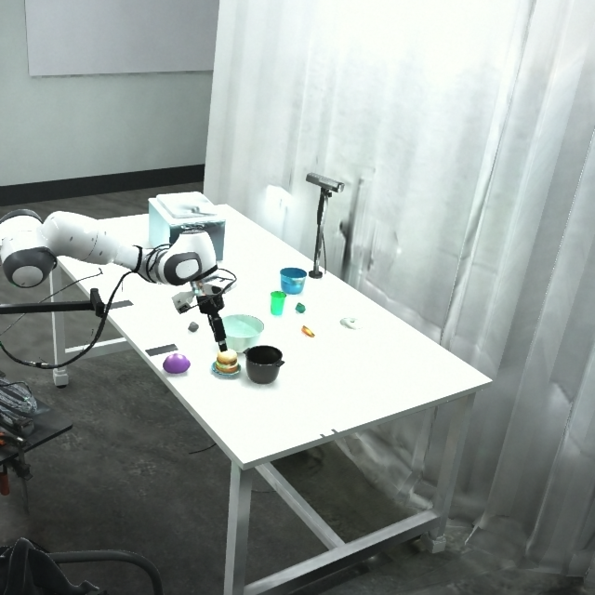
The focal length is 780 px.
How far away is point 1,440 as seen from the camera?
210.1cm

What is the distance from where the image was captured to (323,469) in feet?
10.930

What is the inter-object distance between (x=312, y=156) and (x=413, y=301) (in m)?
0.833

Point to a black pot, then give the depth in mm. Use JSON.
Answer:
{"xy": [257, 369], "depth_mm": 2396}

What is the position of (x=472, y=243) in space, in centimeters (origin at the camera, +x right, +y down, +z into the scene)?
(62.7, -19.5, 278.7)

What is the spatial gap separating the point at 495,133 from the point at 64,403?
2252mm

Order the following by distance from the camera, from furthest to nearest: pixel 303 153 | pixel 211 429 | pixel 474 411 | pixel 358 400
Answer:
pixel 303 153, pixel 474 411, pixel 358 400, pixel 211 429

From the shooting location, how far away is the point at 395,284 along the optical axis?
3.100 metres

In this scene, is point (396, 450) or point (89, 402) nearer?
point (396, 450)

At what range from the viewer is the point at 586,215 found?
2472mm

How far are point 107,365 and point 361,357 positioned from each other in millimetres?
1740

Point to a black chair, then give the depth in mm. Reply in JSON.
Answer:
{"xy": [155, 575], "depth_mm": 1960}

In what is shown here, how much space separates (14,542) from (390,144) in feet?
6.671

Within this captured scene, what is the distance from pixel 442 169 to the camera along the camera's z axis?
2.829 metres

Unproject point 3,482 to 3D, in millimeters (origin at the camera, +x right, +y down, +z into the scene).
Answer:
(-818, 513, 2165)

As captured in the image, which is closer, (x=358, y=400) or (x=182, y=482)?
(x=358, y=400)

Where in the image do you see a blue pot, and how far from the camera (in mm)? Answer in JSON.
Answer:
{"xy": [287, 277], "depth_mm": 2991}

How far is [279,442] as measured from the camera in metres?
2.175

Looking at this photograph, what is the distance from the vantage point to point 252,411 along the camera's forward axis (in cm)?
229.7

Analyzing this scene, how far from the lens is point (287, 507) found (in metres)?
3.101

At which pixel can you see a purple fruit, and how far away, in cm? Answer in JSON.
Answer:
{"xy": [177, 359], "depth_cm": 241.2}
